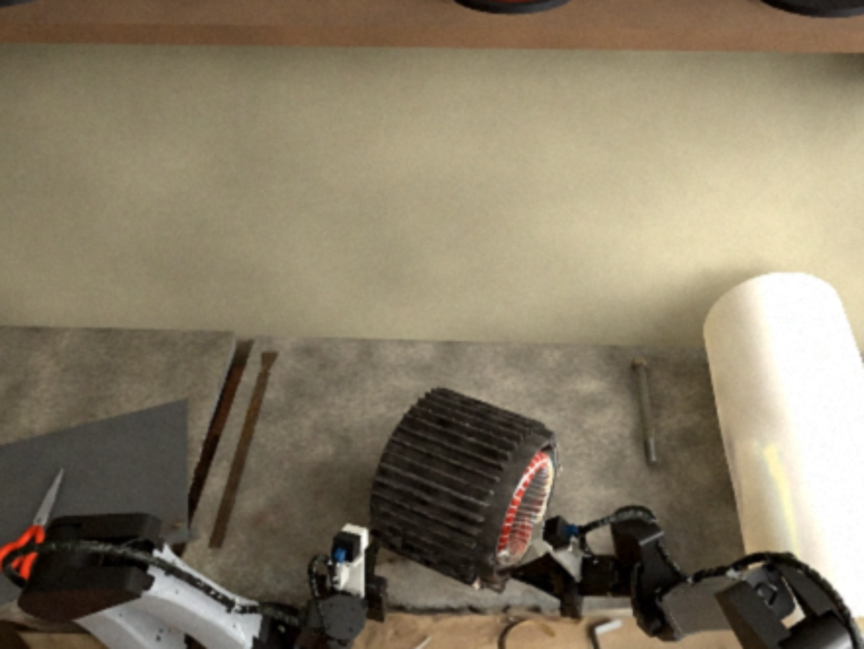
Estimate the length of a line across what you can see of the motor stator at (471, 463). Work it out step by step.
Actual span ≈ 25.1 cm
Edge pixels: (432, 570), (493, 404)
Apparent span = √((493 − 432)² + (570 − 404)²) = 177 px
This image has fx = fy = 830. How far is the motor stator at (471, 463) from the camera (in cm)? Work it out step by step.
Depth = focal length × actual span ÷ apparent span = 830 × 25.1 ÷ 177 = 117.7 cm
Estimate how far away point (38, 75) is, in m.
1.276
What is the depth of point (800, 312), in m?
1.335
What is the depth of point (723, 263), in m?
1.492
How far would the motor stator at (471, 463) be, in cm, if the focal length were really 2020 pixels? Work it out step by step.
Depth = focal length × actual span ÷ apparent span = 2020 × 25.1 ÷ 177 = 286.5 cm
